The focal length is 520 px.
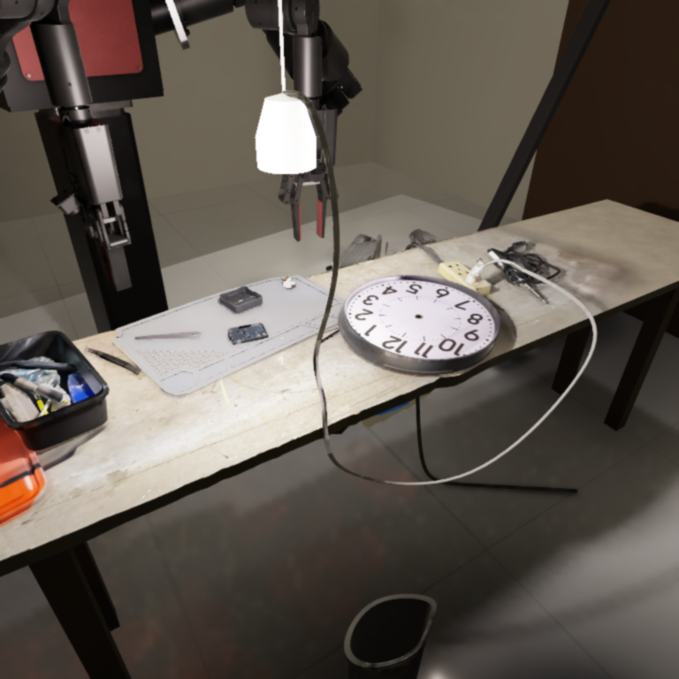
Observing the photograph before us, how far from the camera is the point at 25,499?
552 millimetres

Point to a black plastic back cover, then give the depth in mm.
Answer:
(259, 332), 826 mm

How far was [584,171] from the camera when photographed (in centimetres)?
194.8

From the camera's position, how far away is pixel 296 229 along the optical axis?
96.6cm

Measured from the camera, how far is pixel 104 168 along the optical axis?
0.651 metres

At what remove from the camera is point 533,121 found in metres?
1.464

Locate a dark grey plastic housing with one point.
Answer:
[240,300]

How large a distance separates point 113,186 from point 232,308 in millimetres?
277

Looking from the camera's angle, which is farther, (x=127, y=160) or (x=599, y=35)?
(x=599, y=35)

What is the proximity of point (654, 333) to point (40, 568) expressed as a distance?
1.328 meters

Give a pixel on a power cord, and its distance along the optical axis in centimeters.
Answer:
(337,227), 50.7 centimeters

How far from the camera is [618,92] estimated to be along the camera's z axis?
176.3 centimetres

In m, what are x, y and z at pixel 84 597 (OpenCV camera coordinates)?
(-0.319, 0.322, 0.646)

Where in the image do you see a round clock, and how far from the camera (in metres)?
[406, 335], 0.792 metres

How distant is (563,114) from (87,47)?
166.2 centimetres

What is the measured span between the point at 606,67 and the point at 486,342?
5.017 ft

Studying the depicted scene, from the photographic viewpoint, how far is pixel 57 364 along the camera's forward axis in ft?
2.286

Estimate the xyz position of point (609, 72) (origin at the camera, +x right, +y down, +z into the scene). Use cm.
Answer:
(92.4, -91.5, 176.8)

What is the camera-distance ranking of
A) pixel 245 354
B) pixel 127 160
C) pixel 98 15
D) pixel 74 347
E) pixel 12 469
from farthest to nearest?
pixel 127 160 > pixel 98 15 > pixel 245 354 > pixel 74 347 > pixel 12 469

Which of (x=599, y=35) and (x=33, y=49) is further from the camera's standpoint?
(x=599, y=35)

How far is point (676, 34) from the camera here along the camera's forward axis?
157.1cm
